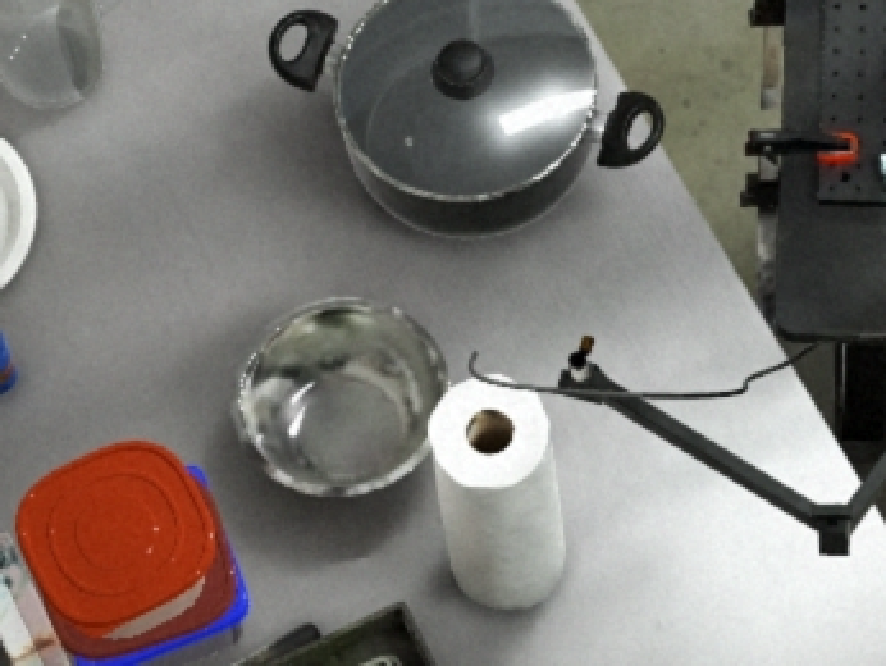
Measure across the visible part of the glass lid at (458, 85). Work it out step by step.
True size ≈ 24.7 cm
Endpoints: (332, 85), (596, 85)
Size in the image = 596 - 332 = 264 px
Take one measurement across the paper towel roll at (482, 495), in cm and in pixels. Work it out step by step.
True size ≈ 10.4 cm
Endpoints: (437, 502), (557, 486)
Size in the image = √((557 - 437)² + (502 - 486)²) = 121 px
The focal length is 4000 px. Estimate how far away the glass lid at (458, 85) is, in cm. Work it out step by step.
Distance from the camera = focal length · true size / size in the image = 4000 · 24.7 / 264 = 374.2 cm
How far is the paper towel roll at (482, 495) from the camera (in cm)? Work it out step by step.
Distance from the camera = focal length · true size / size in the image = 4000 · 10.4 / 121 = 343.8 cm
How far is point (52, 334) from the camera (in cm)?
374.2
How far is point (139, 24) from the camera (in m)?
3.899
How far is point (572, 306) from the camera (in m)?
3.759
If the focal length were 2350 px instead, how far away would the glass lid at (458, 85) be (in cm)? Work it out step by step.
Distance from the camera = focal length · true size / size in the image = 2350 · 24.7 / 264 = 219.9 cm
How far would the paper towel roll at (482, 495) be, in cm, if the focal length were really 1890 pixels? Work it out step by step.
Distance from the camera = focal length · true size / size in the image = 1890 · 10.4 / 121 = 162.4 cm
